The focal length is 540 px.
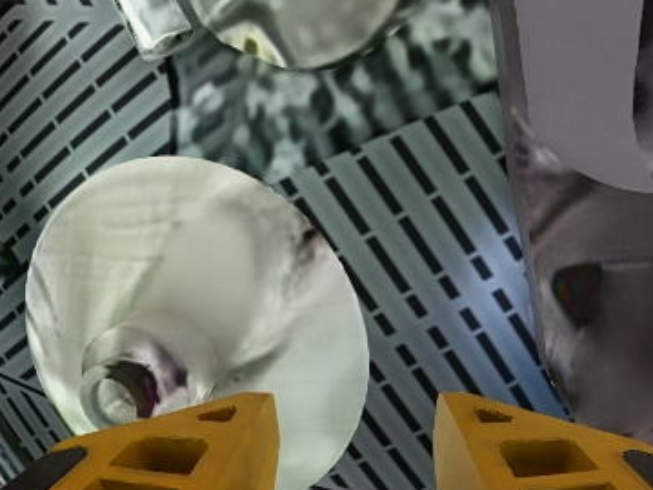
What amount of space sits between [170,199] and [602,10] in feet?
0.492

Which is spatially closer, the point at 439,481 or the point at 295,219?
the point at 439,481

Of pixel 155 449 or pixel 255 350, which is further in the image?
pixel 255 350

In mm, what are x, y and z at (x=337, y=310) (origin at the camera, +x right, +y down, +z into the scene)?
(3, 20, 168)

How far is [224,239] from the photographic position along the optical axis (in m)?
0.169

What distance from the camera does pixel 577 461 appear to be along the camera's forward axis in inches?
2.48

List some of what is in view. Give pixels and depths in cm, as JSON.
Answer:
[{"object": "steel bushing", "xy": [155, 0], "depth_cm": 19.4}]

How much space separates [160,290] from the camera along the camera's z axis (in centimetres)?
17.2

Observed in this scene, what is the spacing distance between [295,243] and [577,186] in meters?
0.100

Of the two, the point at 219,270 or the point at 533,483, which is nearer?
the point at 533,483

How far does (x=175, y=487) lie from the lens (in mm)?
58

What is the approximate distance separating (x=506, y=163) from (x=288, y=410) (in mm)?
123

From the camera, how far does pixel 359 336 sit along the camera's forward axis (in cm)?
16.9

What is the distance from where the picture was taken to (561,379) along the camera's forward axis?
0.619ft

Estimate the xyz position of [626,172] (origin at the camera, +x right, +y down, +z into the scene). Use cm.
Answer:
(9.9, -2.4, 15.9)

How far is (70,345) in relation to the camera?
186 millimetres

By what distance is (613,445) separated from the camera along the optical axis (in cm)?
6.2

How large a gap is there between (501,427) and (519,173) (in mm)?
126
